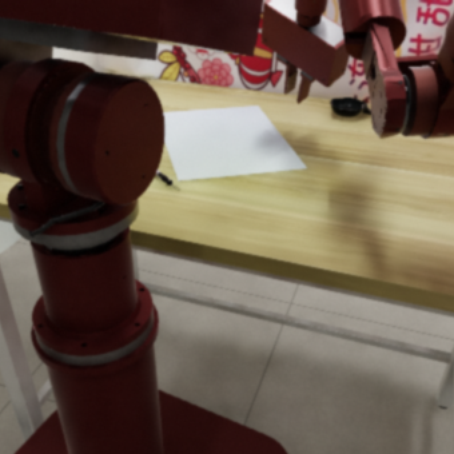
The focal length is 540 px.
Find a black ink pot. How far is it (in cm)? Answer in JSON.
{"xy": [343, 108], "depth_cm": 106.5}
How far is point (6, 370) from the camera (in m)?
1.090
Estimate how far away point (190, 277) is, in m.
1.857
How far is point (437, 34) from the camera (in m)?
0.979
